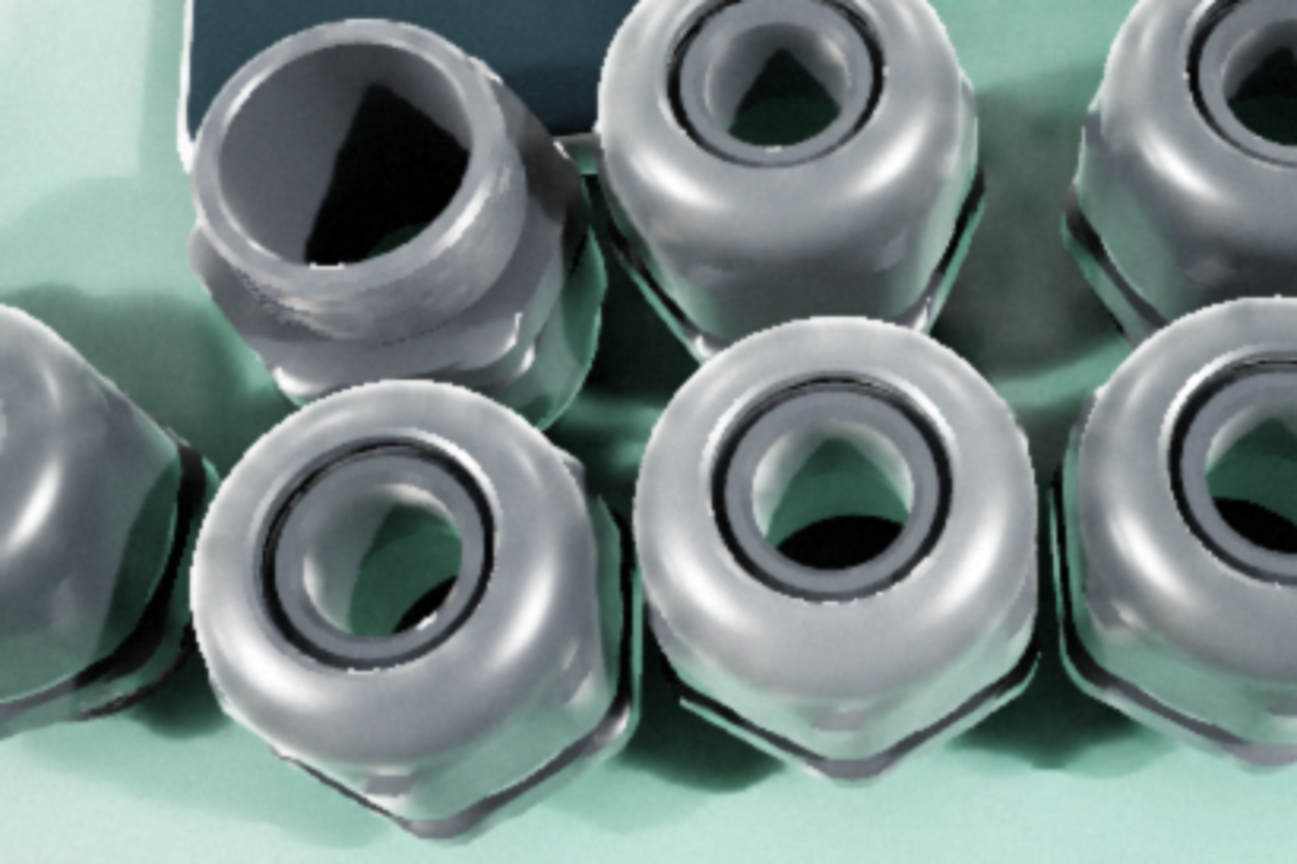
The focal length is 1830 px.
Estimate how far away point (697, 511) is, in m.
0.17
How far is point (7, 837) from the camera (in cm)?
21.2
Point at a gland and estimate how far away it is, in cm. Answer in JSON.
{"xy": [381, 223], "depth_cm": 21.9}
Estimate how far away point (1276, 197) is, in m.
0.18
